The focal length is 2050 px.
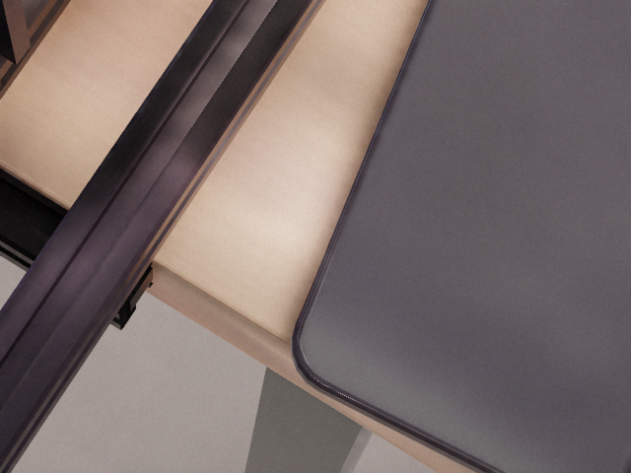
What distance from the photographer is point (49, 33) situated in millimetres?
504

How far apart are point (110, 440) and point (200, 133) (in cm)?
89.9

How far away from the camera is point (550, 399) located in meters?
0.478

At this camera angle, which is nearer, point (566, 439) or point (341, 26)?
point (566, 439)

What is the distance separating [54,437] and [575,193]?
0.907m

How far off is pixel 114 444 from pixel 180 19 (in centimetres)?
87.7

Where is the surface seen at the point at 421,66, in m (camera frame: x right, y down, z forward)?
(0.026, -0.041, 0.498)

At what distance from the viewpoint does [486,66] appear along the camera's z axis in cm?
49.9

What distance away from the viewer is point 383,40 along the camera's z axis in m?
0.509

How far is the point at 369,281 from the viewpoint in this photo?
0.483m

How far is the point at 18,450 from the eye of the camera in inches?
18.51

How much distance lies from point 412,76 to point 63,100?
3.35 inches

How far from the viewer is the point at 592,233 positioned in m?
0.489

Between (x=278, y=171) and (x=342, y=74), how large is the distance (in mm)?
30

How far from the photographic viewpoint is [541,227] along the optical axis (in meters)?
0.489

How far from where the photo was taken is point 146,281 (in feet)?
1.643

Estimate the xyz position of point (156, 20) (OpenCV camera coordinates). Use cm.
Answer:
(-3.9, -5.3, 50.7)

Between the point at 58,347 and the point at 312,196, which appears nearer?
the point at 58,347

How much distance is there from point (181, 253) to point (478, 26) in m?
0.091

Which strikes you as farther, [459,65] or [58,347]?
[459,65]

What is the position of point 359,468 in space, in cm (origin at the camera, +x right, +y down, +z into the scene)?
(2.9, 15.4, 136.4)
